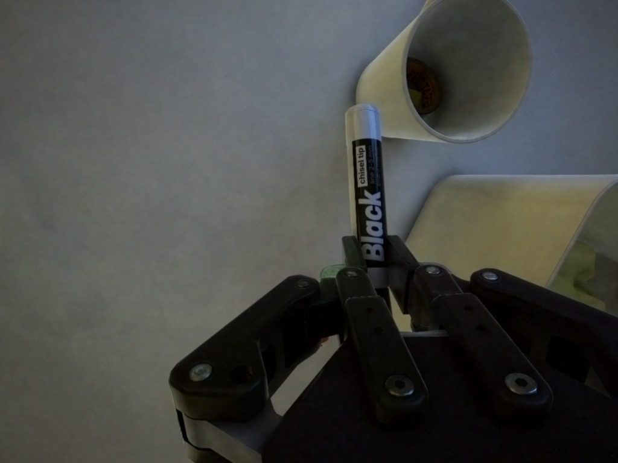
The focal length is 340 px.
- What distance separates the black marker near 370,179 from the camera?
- 6.5 inches
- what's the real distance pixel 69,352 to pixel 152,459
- 5.3 inches
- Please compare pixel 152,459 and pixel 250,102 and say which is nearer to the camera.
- pixel 250,102
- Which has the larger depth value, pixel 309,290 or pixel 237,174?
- pixel 237,174
